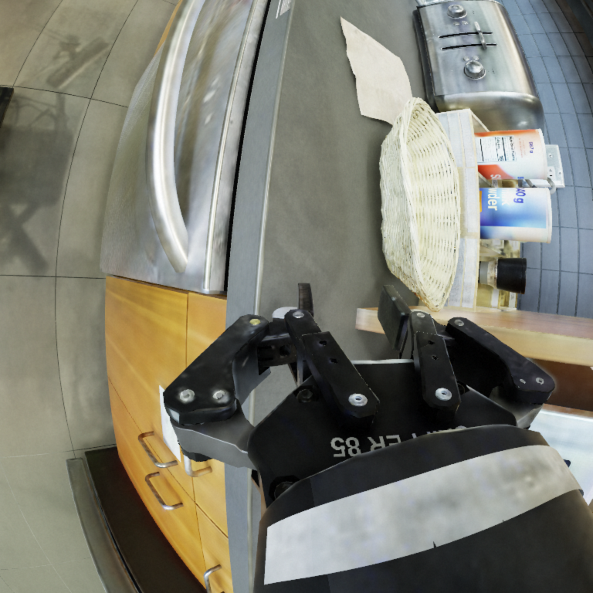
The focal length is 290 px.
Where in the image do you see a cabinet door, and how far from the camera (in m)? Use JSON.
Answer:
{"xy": [162, 505], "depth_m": 0.350}

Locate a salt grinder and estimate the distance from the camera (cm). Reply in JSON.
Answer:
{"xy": [509, 268], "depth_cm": 36.3}

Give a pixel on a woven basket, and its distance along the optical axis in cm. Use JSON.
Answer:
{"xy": [403, 163], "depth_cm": 22.1}

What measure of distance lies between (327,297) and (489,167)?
1.062 feet

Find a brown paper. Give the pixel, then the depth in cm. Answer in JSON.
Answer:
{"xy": [375, 75], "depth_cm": 26.2}

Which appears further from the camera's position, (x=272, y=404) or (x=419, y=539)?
(x=272, y=404)

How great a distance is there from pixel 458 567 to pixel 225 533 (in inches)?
15.15

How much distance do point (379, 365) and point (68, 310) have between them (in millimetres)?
966

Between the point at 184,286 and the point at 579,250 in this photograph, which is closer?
the point at 184,286

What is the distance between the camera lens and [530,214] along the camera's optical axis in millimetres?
280

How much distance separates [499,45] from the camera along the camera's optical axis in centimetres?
28.5

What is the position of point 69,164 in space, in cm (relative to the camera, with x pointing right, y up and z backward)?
(-70.9, 41.3, -65.6)

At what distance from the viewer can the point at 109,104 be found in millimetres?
701

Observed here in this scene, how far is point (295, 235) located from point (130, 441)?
684mm

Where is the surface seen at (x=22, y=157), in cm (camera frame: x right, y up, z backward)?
(-82.4, 41.7, -53.6)

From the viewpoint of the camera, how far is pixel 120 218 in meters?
0.48

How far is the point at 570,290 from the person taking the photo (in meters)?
0.44

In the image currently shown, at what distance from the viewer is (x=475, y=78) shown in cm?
32.1

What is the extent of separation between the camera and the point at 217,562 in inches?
11.93

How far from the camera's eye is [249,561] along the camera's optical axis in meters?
0.20

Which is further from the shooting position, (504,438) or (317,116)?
(317,116)
